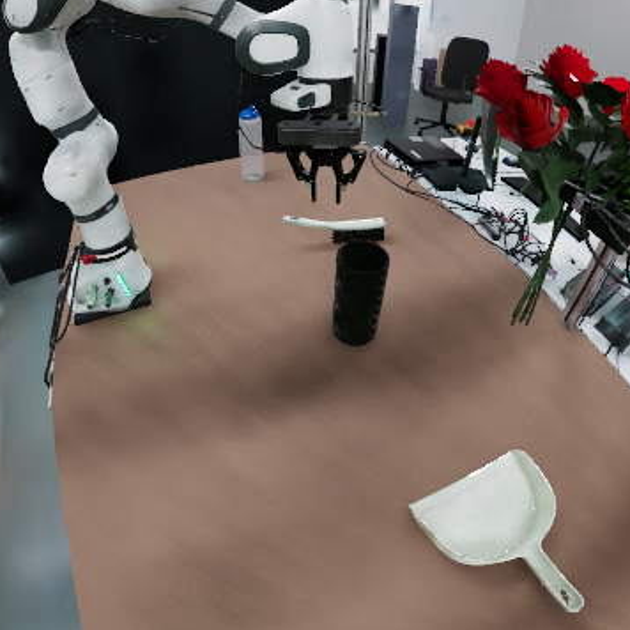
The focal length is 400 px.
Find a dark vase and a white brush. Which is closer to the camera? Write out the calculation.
Dark vase: pixel (365, 262), depth ≈ 75.7 cm
White brush: pixel (367, 230), depth ≈ 104.2 cm
Depths: 75.7 < 104.2
Answer: dark vase
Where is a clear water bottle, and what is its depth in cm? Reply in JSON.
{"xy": [253, 122], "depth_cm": 116.0}
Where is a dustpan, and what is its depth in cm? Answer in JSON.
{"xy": [496, 510], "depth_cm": 54.2}
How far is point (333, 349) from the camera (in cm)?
79.2
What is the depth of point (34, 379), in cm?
148.9
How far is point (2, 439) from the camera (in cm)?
124.3
